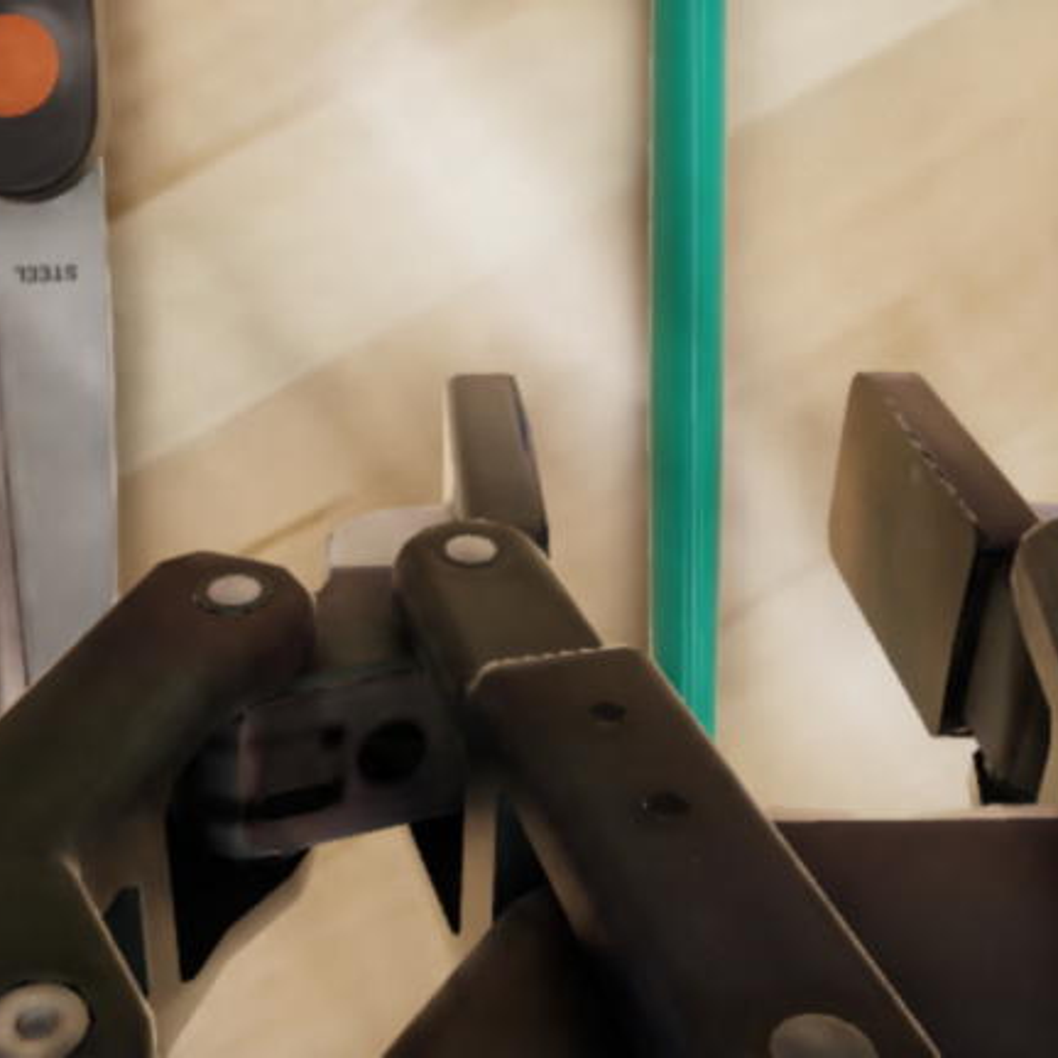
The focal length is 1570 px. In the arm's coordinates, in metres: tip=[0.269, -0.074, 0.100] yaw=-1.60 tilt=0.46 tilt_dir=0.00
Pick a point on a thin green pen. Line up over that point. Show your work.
Thin green pen: pixel (689, 28)
Going straight down, the gripper lands at: (659, 451)
Error right in the image ≈ 0.003 m
Error up in the image ≈ 0.046 m
Image right, in the arm's axes = (cos(yaw), sin(yaw)) = (cos(-1.60), sin(-1.60)) = (-0.029, -1.000)
Image up, in the arm's axes = (-sin(yaw), cos(yaw)) = (1.000, -0.029)
Move = error right * image right + error up * image up = 0.003 * (-0.029, -1.000) + 0.046 * (1.000, -0.029) = (0.046, -0.004) m
Target = tip + move = (0.269, -0.074) + (0.046, -0.004) = (0.315, -0.078) m
Length of the move = sqrt(0.046^2 + (-0.004)^2) = 0.046 m
Lined up before moving (within 0.02 m)? 0.046 >= 0.02, so no
